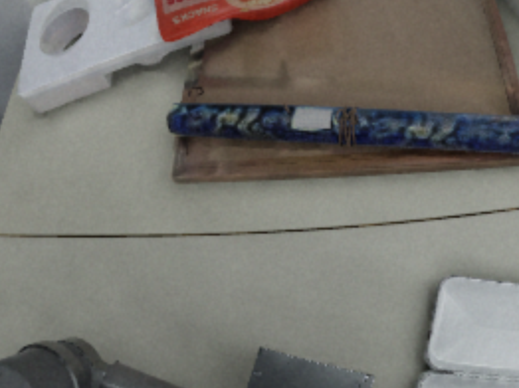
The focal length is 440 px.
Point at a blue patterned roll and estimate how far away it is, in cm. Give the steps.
Pixel: (458, 129)
Edge pixels: (350, 146), (352, 107)
Span in pixels = sqrt((352 - 350)^2 + (146 - 107)^2) = 39 px
Physical span: about 3.8 cm
Depth = focal length * physical span / span in pixels = 440 * 3.8 / 39 = 42.9 cm
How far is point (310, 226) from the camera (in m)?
0.445
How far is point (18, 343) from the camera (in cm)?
46.0
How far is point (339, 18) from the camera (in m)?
0.535
